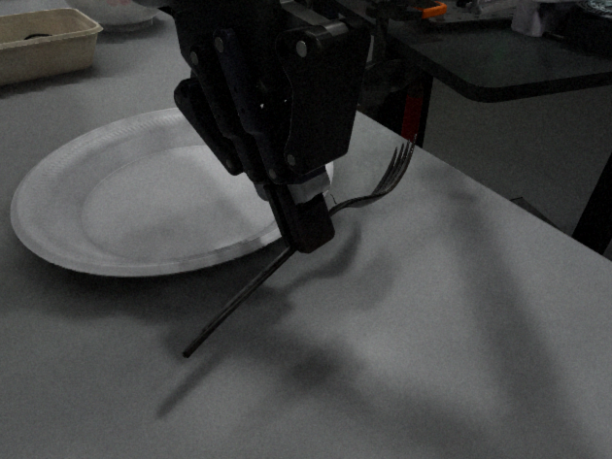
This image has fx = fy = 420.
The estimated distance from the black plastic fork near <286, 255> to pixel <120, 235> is 15 cm.
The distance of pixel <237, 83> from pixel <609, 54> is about 44 cm.
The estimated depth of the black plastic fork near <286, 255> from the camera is 21 cm.
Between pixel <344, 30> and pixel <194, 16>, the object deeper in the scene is pixel <194, 16>.
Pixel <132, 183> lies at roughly 35 cm from the camera.
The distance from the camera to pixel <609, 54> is 42 cm.
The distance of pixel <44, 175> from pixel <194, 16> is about 21 cm.
